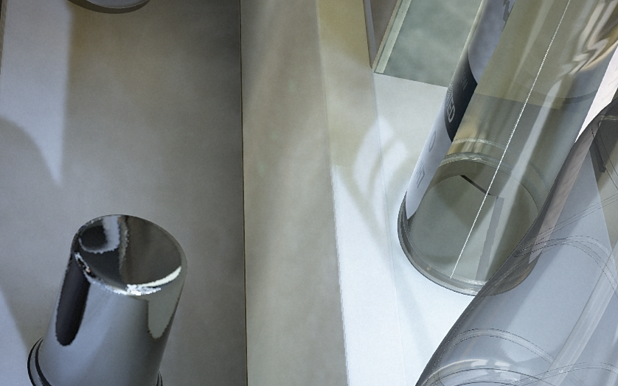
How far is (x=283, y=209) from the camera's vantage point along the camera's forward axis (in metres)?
0.820

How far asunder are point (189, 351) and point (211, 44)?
19.6cm

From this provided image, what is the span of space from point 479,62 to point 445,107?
3.2cm

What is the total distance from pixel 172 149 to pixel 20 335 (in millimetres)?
137

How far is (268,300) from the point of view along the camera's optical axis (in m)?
0.812

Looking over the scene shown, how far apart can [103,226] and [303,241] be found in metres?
0.070

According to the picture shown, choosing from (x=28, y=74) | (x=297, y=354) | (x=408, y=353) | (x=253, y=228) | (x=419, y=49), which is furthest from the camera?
(x=28, y=74)

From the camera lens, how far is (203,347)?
0.829 m

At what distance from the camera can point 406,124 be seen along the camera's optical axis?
2.609 ft

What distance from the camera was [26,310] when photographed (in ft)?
2.681

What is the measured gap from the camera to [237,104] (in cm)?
94.9

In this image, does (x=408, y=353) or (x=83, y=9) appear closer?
(x=408, y=353)

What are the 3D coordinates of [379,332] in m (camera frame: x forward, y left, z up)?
(0.705, -0.022, -0.044)

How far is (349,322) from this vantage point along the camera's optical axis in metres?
0.705

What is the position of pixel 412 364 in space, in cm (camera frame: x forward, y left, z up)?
(69.8, -3.2, -5.4)

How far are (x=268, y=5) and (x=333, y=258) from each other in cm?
22.9

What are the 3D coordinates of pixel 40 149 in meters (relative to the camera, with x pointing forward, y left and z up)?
(0.889, 0.107, 0.017)

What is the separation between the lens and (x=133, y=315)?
0.755 metres

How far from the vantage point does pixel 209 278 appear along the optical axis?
2.818 feet

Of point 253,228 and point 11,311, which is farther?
point 253,228

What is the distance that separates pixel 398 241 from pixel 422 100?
0.276ft

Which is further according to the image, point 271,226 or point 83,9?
point 83,9

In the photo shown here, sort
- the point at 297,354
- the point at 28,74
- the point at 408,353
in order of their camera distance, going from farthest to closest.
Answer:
the point at 28,74 → the point at 297,354 → the point at 408,353
